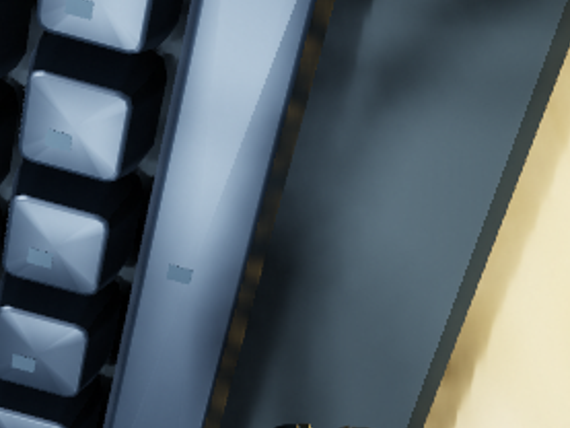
1. please estimate depth for the spot at (445, 11)
a. 0.07 meters
b. 0.26 meters
c. 0.11 meters
d. 0.17 meters
d
2. Pick the farther one: the spot at (466, 373) or the spot at (365, 19).
a. the spot at (466, 373)
b. the spot at (365, 19)
a
3. What's the depth of the spot at (505, 17) in this frame?
a. 0.10 meters
b. 0.17 meters
c. 0.06 meters
b
4. how far between the spot at (470, 99) and the spot at (365, 19)
a. 0.04 meters
b. 0.02 meters
c. 0.08 meters
b
5. Estimate the real-world distance between the spot at (505, 17) and the spot at (344, 136). (in m) A rough figure will do.
0.03 meters
6. Has the spot at (344, 136) got more than 0.09 meters of space between it and the camera?
a. No
b. Yes
b
7. Checking: how far is the spot at (470, 99) from my camera right now?
a. 0.09 meters
b. 0.17 meters
b
